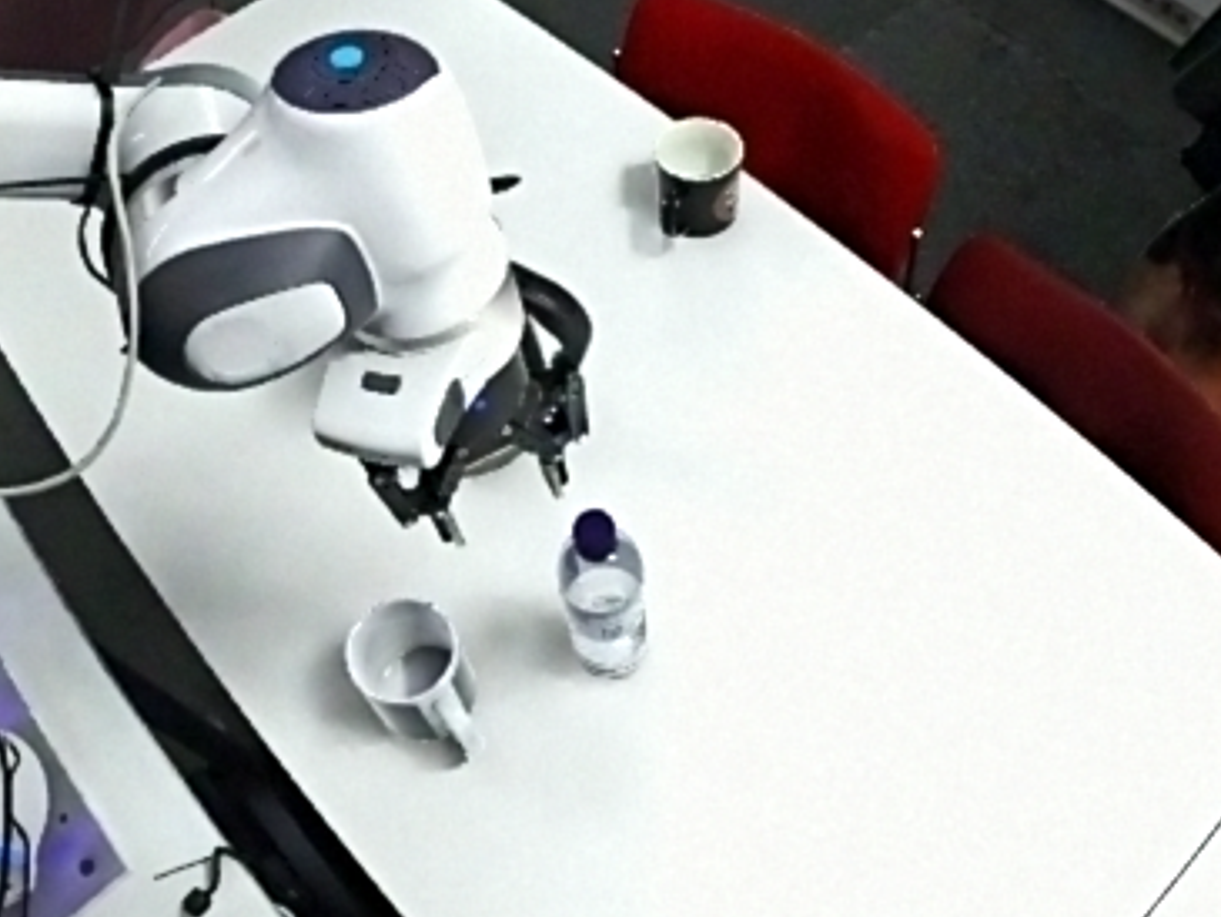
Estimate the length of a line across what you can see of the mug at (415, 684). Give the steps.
Actual size ≈ 8.5 cm
Endpoints: (371, 705), (468, 660)
Size in the image = √((468 − 371)² + (705 − 660)²) = 107 px
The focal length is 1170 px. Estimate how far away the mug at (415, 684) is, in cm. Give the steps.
Depth = focal length × actual size ÷ size in the image = 1170 × 8.5 ÷ 107 = 92.9 cm
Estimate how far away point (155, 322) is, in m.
0.45
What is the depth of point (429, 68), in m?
0.45
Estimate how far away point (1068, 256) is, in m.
2.13
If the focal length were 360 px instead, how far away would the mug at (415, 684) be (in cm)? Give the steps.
Depth = focal length × actual size ÷ size in the image = 360 × 8.5 ÷ 107 = 28.6 cm
